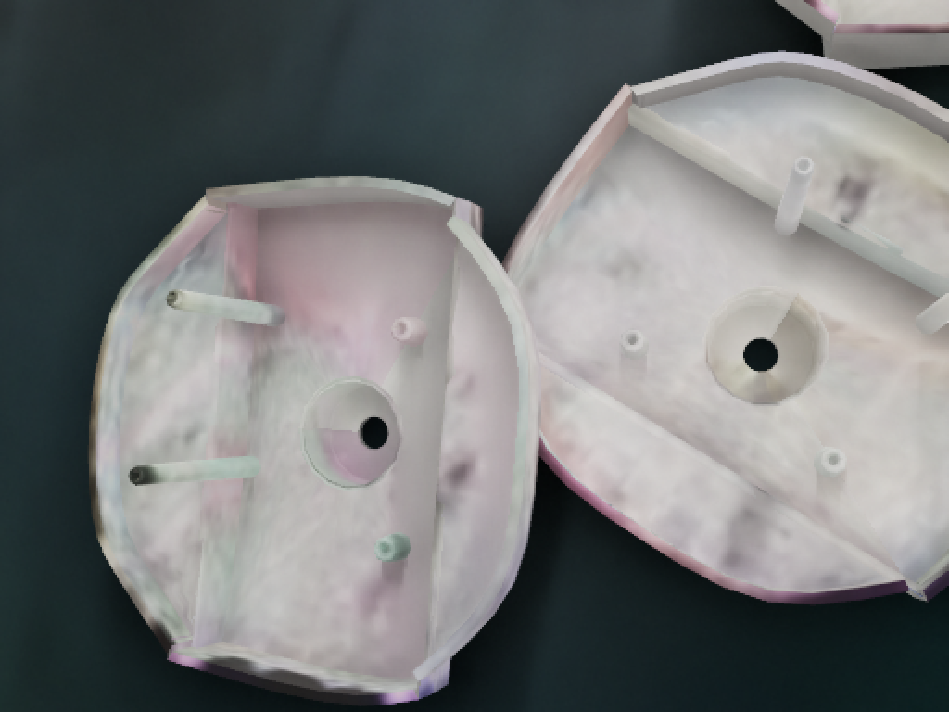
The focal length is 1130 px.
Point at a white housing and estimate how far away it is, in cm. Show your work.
Pixel: (275, 332)
Edges: (290, 694), (337, 178)
Size in pixels = √((337 - 290)² + (694 - 178)²) = 518 px
True size ≈ 11.2 cm
Depth = focal length × true size / size in pixels = 1130 × 11.2 / 518 = 24.4 cm
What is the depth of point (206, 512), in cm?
25.6
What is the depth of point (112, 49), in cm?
30.2
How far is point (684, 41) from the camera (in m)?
0.272
